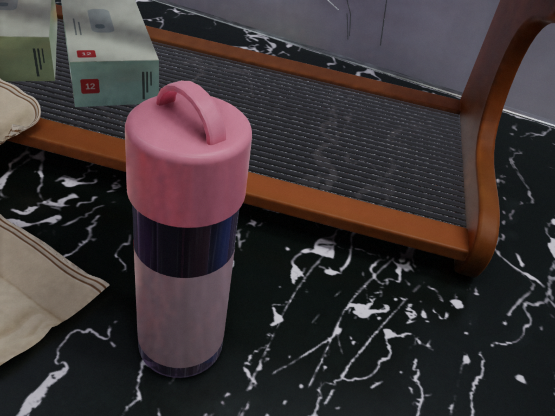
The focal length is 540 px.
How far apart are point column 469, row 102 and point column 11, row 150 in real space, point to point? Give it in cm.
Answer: 32.1 cm
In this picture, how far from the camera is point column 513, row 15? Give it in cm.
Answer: 33.6 cm
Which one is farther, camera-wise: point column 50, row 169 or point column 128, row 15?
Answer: point column 128, row 15
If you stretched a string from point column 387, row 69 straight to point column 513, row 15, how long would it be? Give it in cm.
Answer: 20.7 cm
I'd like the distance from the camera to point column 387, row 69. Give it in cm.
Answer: 53.8 cm
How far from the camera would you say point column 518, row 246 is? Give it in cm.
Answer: 34.4 cm
